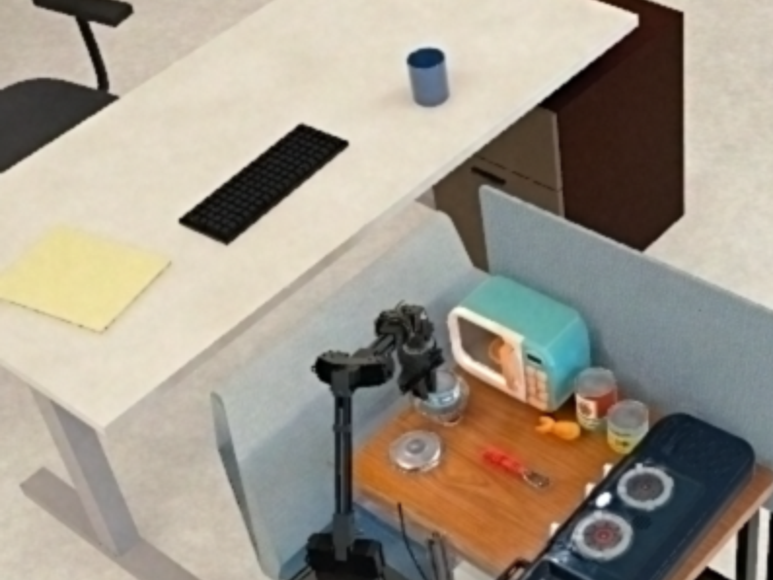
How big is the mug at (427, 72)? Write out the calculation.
Physical size ~ 12.4 cm
Endpoints: (424, 46), (432, 106)
Size in the image = sqrt((432 - 424)**2 + (106 - 46)**2) = 61 px
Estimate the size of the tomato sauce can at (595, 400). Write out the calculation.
Physical size ~ 10.3 cm
Endpoints: (595, 368), (595, 431)
Size in the image = 431 - 368 = 63 px
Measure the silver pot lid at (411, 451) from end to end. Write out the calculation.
Physical size ~ 9.5 cm
Endpoints: (387, 451), (445, 451)
Size in the image = 445 - 387 = 58 px
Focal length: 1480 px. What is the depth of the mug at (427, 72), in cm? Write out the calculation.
Depth = focal length * physical size / size in the image = 1480 * 12.4 / 61 = 300.9 cm
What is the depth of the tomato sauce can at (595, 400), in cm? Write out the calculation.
Depth = focal length * physical size / size in the image = 1480 * 10.3 / 63 = 242.0 cm
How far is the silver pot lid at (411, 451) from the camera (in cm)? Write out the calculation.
Depth = focal length * physical size / size in the image = 1480 * 9.5 / 58 = 242.4 cm
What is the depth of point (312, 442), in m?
2.480
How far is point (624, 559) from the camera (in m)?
2.179
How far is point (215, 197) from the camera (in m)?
2.878
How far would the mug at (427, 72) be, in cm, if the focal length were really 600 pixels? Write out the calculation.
Depth = focal length * physical size / size in the image = 600 * 12.4 / 61 = 122.0 cm
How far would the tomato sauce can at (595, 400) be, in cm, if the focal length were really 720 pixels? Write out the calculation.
Depth = focal length * physical size / size in the image = 720 * 10.3 / 63 = 117.7 cm
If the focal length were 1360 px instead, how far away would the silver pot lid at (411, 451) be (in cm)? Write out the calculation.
Depth = focal length * physical size / size in the image = 1360 * 9.5 / 58 = 222.8 cm
